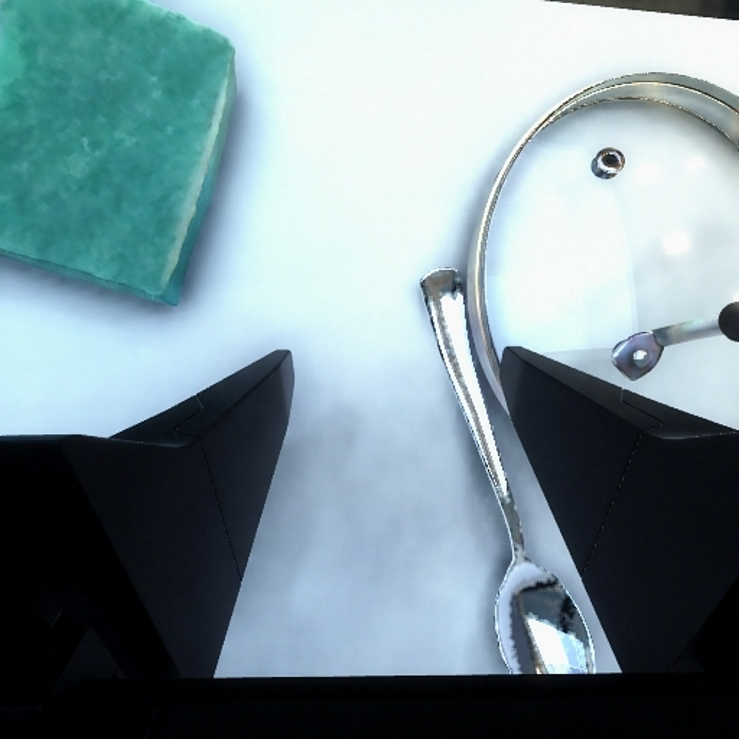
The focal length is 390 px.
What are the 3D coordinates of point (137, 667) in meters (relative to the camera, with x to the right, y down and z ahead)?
(-0.032, 0.041, 0.055)

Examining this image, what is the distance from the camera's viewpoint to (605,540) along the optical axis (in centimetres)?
7.1

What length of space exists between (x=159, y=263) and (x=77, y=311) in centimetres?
3.7

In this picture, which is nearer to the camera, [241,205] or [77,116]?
[77,116]

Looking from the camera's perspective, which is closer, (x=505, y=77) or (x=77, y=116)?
(x=77, y=116)

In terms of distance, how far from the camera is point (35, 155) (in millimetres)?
109

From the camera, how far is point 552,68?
0.159 meters

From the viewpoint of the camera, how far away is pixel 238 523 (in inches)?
3.03

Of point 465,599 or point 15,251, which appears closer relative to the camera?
point 15,251

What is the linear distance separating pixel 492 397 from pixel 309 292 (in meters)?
0.082

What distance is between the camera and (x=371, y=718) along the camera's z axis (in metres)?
0.029

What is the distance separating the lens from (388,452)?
14.8 centimetres

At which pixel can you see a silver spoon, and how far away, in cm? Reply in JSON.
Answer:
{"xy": [524, 601], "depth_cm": 15.8}

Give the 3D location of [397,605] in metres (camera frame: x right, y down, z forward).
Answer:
(0.011, 0.090, 0.150)

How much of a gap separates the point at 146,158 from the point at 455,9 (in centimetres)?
13.0

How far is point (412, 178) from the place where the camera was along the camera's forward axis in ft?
0.488

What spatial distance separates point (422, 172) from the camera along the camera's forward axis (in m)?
0.150
